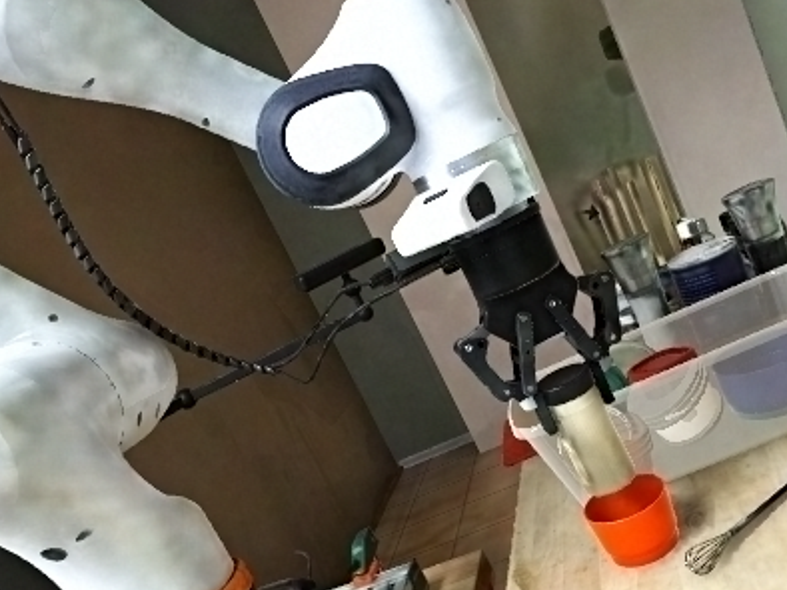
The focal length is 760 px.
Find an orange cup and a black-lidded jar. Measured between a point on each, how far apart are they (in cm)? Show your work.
Orange cup: pixel (632, 541), depth ≈ 62.8 cm
Black-lidded jar: pixel (596, 445), depth ≈ 62.0 cm
Gap across the image ≈ 8.5 cm
Depth gap = 62.8 - 62.0 = 0.8 cm
Straight-line distance = √(gap across the image² + depth gap²) = √(8.5² + 0.8²) = 8.5 cm
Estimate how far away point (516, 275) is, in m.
0.566
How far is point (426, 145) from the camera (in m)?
0.541
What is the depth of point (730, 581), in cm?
57.1
